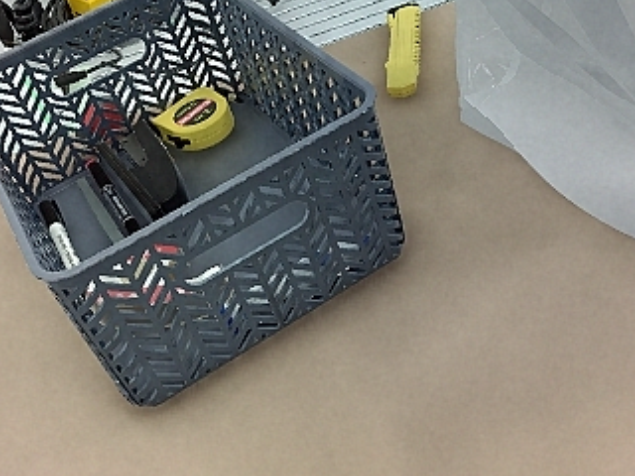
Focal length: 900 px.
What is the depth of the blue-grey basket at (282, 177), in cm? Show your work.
Actual size ≈ 21.9 cm
Edge pixels: (24, 257), (370, 83)
Size in the image = sqrt((370 - 24)^2 + (257 - 83)^2) = 387 px
Depth = focal length * actual size / size in the image = 900 * 21.9 / 387 = 50.9 cm
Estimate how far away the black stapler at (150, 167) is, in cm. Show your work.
Actual size ≈ 4.5 cm
Edge pixels: (119, 186), (171, 156)
Size in the image = sqrt((171 - 119)^2 + (186 - 156)^2) = 60 px
Depth = focal length * actual size / size in the image = 900 * 4.5 / 60 = 67.5 cm
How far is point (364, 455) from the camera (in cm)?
48.5
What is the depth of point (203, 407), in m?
0.539
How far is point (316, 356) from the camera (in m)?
0.548
